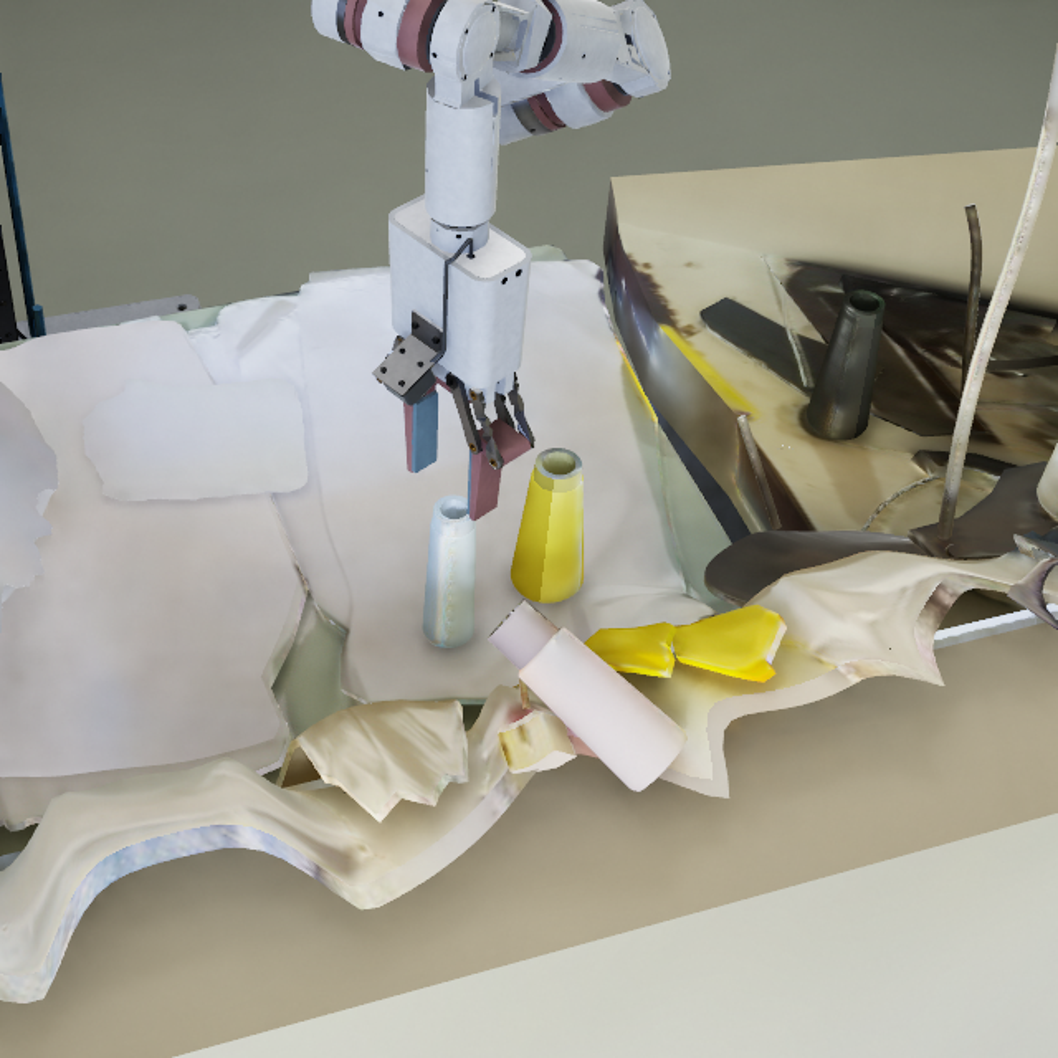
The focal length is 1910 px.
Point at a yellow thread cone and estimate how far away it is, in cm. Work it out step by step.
Location: (543, 571)
Edges: (521, 525), (583, 525)
Apparent span = 583 - 521 = 62 px
Actual span: about 4.3 cm
Depth = focal length * actual span / apparent span = 1910 * 4.3 / 62 = 132.5 cm
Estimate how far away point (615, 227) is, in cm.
169.2
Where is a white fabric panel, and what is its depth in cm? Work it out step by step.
Location: (169, 462)
Edges: (84, 441), (304, 434)
Apparent span = sqrt((304 - 84)^2 + (441 - 434)^2) = 220 px
Actual span: about 16.5 cm
Depth = focal length * actual span / apparent span = 1910 * 16.5 / 220 = 143.2 cm
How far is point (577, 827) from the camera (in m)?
1.091
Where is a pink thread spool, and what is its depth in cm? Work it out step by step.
Location: (607, 706)
Edges: (510, 613), (666, 768)
Apparent span = sqrt((666 - 510)^2 + (768 - 613)^2) = 220 px
Actual span: about 12.3 cm
Depth = focal length * actual span / apparent span = 1910 * 12.3 / 220 = 106.8 cm
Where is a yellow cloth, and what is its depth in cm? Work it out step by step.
Location: (754, 650)
Edges: (591, 635), (778, 644)
Apparent span = sqrt((778 - 591)^2 + (644 - 635)^2) = 187 px
Actual span: about 11.0 cm
Depth = focal length * actual span / apparent span = 1910 * 11.0 / 187 = 112.4 cm
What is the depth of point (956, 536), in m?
1.352
